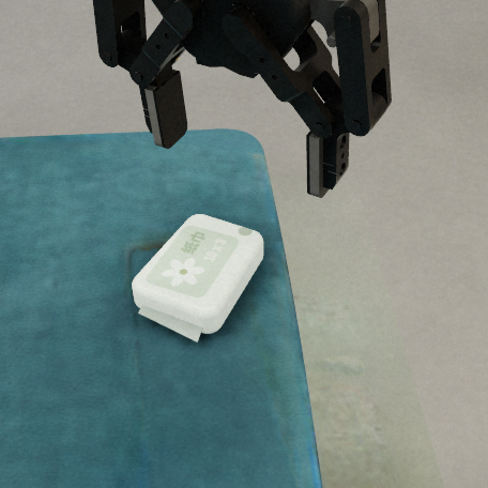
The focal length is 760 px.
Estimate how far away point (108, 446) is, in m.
0.383
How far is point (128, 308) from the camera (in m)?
0.453
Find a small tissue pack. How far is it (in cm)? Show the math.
Location: (207, 254)
Edges: (159, 249), (238, 297)
Apparent size = sqrt((238 - 159)^2 + (297 - 249)^2) = 92 px
Physical size ≈ 5.7 cm
Distance = focal length * physical size / apparent size = 760 * 5.7 / 92 = 47.1 cm
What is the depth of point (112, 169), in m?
0.554
